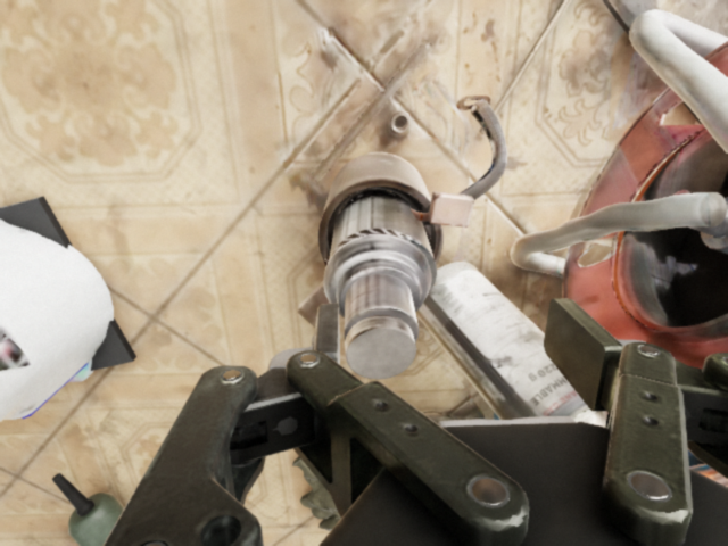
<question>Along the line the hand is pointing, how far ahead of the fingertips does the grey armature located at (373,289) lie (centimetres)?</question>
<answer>3.5 cm ahead.</answer>
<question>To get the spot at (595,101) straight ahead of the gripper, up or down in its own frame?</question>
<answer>In gripper coordinates, the vertical direction toward the spot at (595,101) is up.</answer>
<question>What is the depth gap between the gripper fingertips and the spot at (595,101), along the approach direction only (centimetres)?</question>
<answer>It's 21.2 cm.</answer>
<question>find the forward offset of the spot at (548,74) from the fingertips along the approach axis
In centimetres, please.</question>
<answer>Approx. 21.1 cm.</answer>
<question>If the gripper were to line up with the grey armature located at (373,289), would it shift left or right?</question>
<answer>It's left for the grey armature located at (373,289).</answer>
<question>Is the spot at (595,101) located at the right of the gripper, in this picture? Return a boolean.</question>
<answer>True</answer>
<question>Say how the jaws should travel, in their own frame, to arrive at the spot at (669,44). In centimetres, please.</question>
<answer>You'd move 15.0 cm right, 10.8 cm up and 12.3 cm forward.</answer>
